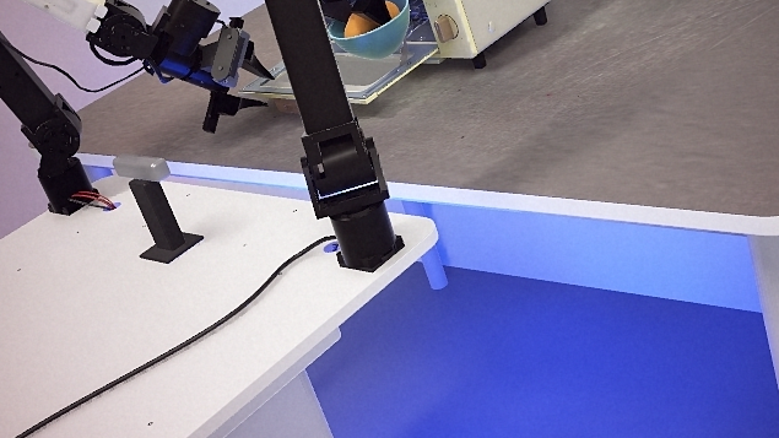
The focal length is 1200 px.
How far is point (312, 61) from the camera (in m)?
1.246
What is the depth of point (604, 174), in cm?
132.1
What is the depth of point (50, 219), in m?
1.686
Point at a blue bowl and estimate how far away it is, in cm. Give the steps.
Pixel: (377, 42)
Opposite edges: (341, 48), (409, 13)
Apparent size = sqrt((409 - 341)**2 + (48 - 13)**2) = 76 px
True size ~ 10.4 cm
Depth = focal length * true size / apparent size = 1200 * 10.4 / 76 = 164.2 cm
